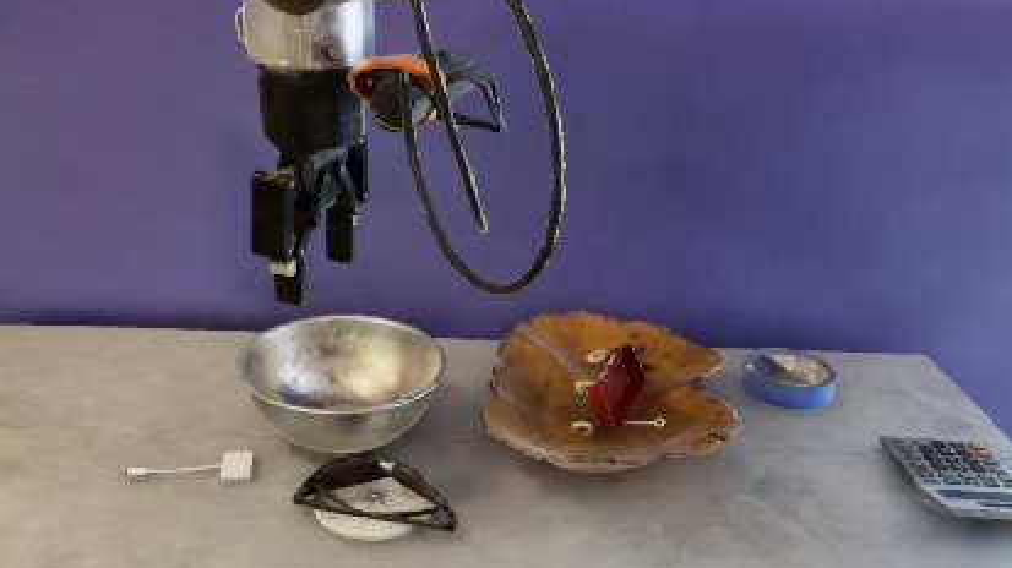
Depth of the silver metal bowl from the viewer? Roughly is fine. 37 in
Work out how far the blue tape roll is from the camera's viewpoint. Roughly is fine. 38 in
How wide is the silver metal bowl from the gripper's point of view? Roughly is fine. 7 in
